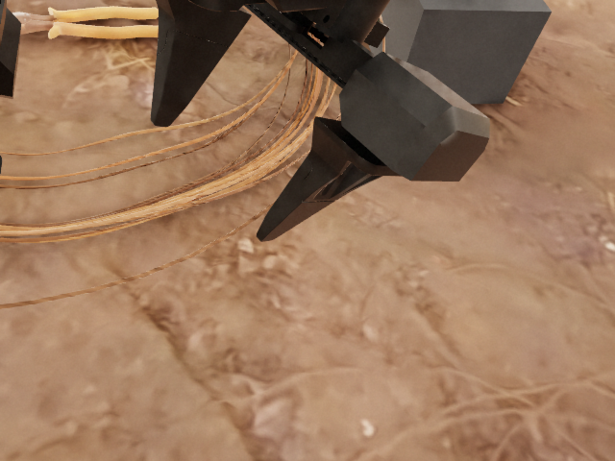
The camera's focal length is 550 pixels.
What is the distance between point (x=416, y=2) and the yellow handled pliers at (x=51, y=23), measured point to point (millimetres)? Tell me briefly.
Straight-line distance, point (x=416, y=2) to the yellow handled pliers at (x=51, y=23): 395 mm.

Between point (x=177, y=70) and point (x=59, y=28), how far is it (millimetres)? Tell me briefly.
A string stretched from point (x=59, y=28) to point (x=177, y=70) would measure 415 mm.

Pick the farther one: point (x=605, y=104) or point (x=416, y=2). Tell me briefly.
Looking at point (x=605, y=104) and point (x=416, y=2), the one further back is point (x=605, y=104).

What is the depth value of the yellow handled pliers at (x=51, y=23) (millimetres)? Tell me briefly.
In camera coordinates, the yellow handled pliers at (x=51, y=23) has a depth of 606 mm.

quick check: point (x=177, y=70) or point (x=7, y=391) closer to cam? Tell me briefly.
Of point (x=177, y=70) and point (x=7, y=391), the camera is closer to point (x=177, y=70).

